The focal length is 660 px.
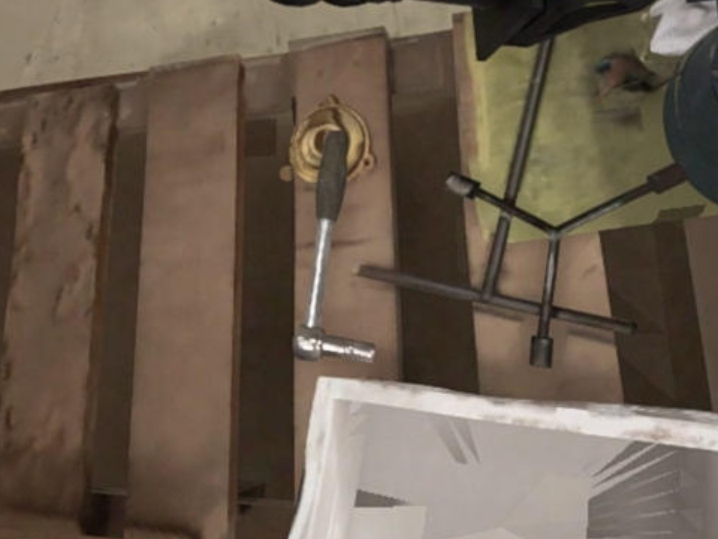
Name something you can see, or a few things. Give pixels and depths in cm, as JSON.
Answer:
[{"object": "open white box", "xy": [446, 508], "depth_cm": 51.5}, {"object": "ratchet wrench", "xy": [316, 342], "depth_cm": 54.0}]

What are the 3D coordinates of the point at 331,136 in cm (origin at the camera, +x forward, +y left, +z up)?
(55.1, 2.6, 11.6)

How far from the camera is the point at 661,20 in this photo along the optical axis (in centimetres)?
51.8

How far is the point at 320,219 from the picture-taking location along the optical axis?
55.3 cm

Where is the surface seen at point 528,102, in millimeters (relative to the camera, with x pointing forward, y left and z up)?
(540, -135, 140)

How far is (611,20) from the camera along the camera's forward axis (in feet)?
1.775

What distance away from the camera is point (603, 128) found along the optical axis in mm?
532

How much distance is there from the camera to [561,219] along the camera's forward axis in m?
0.533

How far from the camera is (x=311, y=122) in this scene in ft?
1.924

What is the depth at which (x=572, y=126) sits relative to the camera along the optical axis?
1.763 feet

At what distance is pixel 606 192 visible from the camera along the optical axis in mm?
528

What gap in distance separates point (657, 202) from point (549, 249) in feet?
0.287
